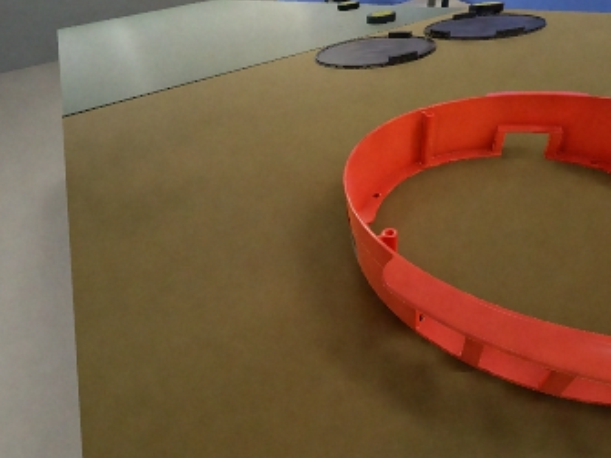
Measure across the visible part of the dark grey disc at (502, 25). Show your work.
True size ~ 20.8 cm
Endpoints: (430, 25), (547, 25)
Apparent size = 547 - 430 = 117 px
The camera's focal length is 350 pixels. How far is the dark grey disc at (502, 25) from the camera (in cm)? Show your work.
Depth = focal length * true size / apparent size = 350 * 20.8 / 117 = 62.2 cm
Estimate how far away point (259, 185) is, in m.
0.293
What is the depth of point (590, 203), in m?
0.224
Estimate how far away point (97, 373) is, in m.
0.170
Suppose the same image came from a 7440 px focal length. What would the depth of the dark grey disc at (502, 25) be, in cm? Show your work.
Depth = focal length * true size / apparent size = 7440 * 20.8 / 117 = 1322.7 cm
